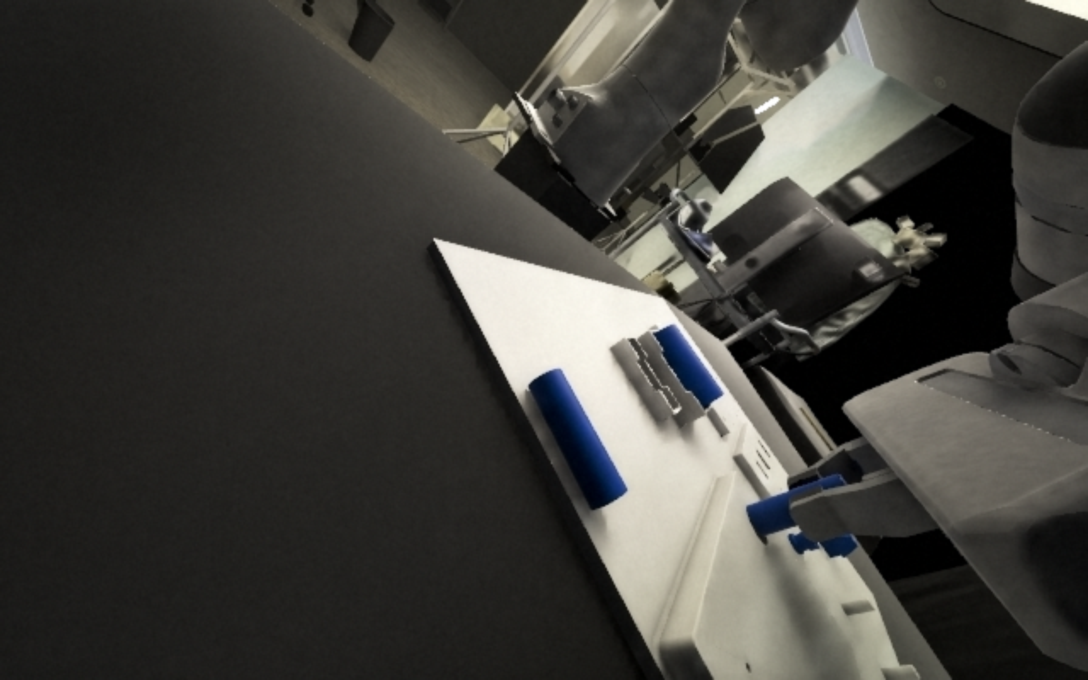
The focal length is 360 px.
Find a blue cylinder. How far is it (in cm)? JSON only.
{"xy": [578, 429], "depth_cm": 12.8}
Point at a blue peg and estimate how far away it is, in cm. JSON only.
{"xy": [770, 512], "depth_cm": 19.2}
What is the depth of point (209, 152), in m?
0.11
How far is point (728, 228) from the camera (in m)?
1.46
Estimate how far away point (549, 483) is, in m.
0.13
